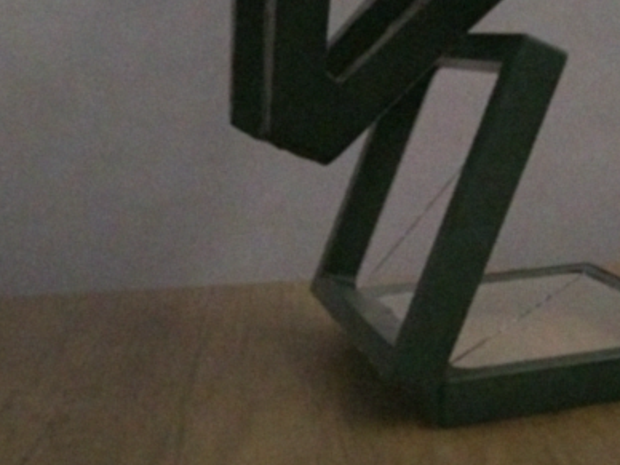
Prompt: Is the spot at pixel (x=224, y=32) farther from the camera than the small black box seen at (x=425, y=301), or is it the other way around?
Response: spot at pixel (x=224, y=32)

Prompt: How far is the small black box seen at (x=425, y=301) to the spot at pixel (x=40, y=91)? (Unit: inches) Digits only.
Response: 8.6

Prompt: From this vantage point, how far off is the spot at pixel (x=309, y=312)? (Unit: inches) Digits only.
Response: 10.5

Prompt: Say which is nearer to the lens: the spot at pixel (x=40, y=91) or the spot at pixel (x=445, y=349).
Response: spot at pixel (x=445, y=349)

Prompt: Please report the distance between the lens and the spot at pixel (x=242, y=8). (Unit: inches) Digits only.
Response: 8.3

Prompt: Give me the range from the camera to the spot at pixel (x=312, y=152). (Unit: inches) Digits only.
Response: 7.2

